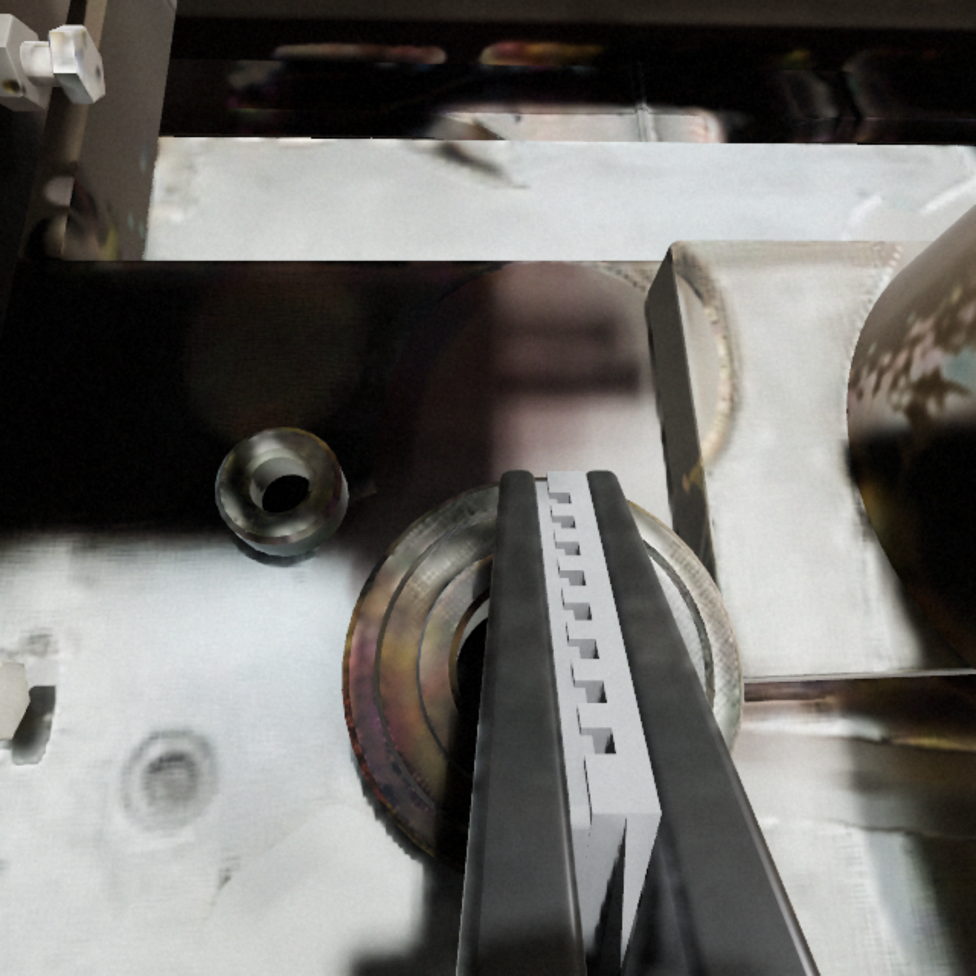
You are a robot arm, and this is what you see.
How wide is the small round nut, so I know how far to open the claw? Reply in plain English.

Close to 1.9 centimeters.

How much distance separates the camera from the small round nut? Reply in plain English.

About 10.7 centimeters from the camera.

